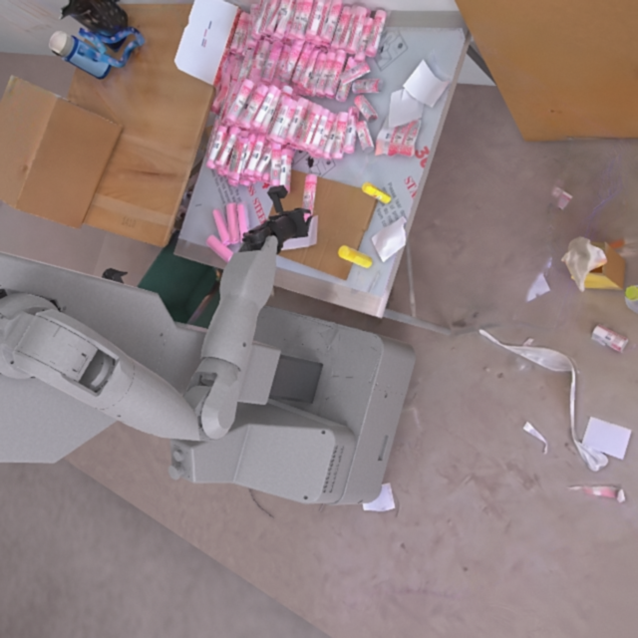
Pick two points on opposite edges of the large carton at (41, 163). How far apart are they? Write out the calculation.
Real size ≈ 37.3 cm
Edge pixels: (22, 211), (67, 99)
Size in the image = √((67 − 22)² + (211 − 99)²) = 121 px
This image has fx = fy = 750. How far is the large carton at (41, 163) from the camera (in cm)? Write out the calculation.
Distance = focal length × real size ÷ size in the image = 750 × 37.3 ÷ 121 = 231.2 cm
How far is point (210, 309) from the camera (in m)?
2.60
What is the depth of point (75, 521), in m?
3.11
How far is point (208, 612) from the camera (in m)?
2.61
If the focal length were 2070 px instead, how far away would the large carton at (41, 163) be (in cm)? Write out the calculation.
Distance = focal length × real size ÷ size in the image = 2070 × 37.3 ÷ 121 = 638.1 cm
